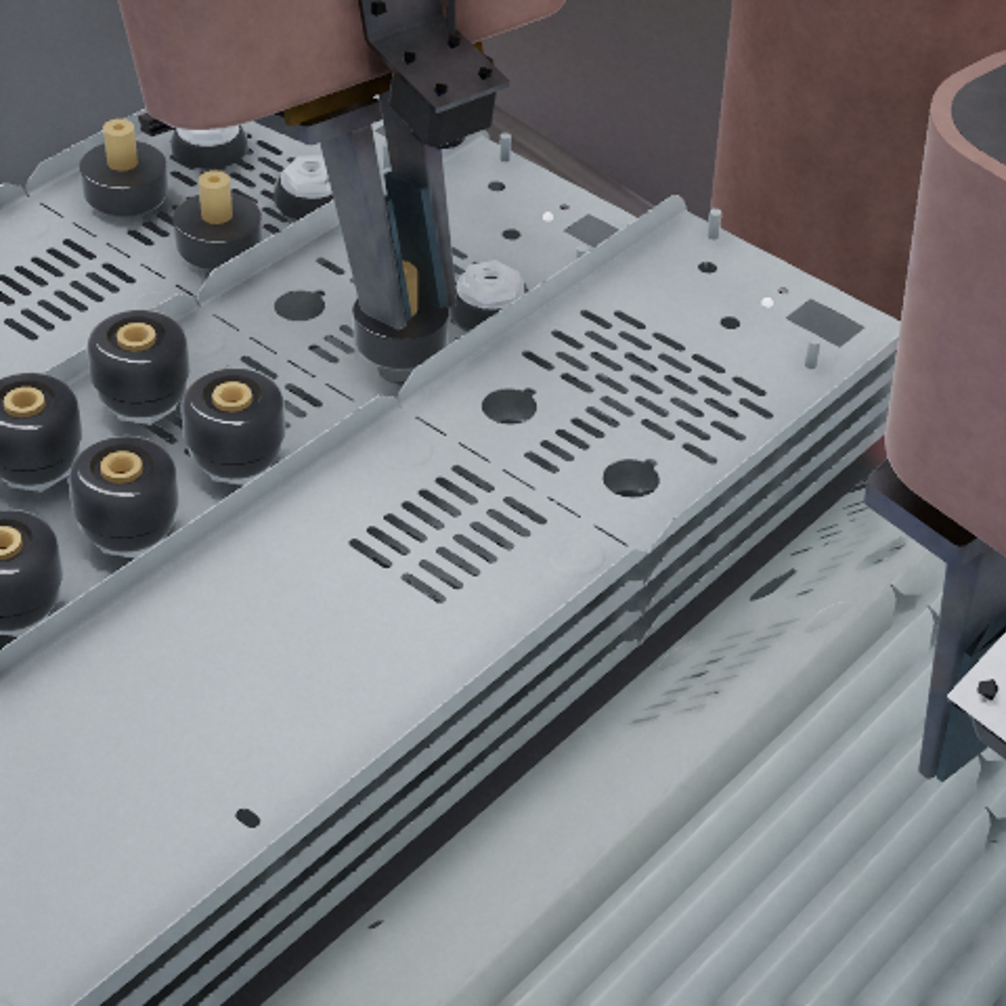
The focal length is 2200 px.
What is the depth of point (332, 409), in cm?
73.2
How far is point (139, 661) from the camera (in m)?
0.610
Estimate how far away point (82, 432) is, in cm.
71.5
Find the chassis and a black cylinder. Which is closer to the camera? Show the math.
Chassis: at (747, 935), depth ≈ 53.3 cm
Black cylinder: at (156, 367), depth ≈ 69.7 cm
Comparison: 53.3 < 69.7
Answer: chassis
